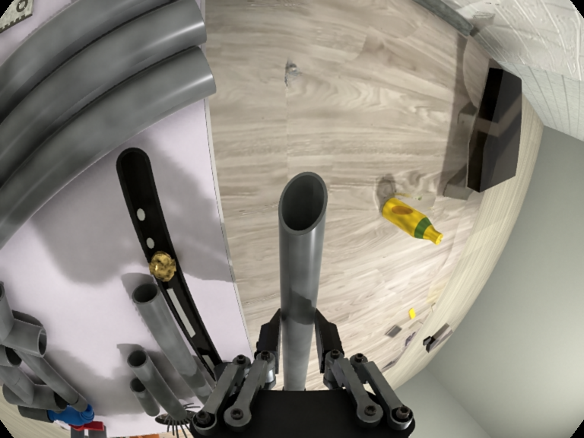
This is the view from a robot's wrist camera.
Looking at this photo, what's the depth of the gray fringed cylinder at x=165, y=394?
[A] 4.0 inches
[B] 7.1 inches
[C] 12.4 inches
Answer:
B
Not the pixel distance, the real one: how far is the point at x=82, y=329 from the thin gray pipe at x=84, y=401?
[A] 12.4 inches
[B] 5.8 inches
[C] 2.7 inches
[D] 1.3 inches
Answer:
B
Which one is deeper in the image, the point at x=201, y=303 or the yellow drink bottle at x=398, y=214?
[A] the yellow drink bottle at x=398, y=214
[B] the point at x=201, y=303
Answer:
A
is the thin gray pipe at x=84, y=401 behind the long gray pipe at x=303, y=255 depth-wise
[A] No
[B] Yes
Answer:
B
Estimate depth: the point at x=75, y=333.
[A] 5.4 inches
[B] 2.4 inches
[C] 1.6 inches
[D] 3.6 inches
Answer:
A
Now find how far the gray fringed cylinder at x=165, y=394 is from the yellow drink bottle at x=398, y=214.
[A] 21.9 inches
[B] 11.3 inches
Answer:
A
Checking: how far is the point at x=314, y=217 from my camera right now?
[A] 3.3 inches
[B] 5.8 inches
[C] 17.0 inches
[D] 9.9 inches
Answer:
B
